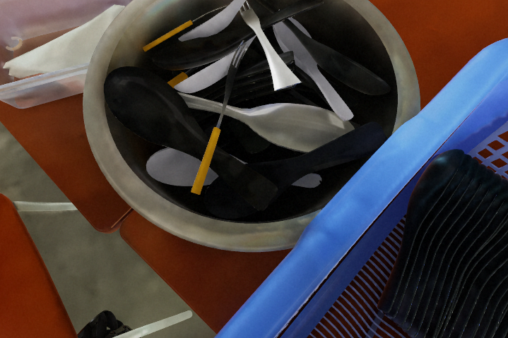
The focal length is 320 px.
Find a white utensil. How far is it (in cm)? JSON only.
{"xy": [207, 28], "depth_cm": 27.8}
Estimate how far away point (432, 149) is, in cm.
19.5
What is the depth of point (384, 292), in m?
0.265
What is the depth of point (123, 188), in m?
0.222
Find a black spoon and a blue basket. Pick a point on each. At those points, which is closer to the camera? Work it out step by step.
Black spoon: at (169, 118), depth ≈ 25.9 cm
Blue basket: at (507, 69), depth ≈ 21.5 cm
Compare the depths: 21.5 < 25.9
Closer: blue basket
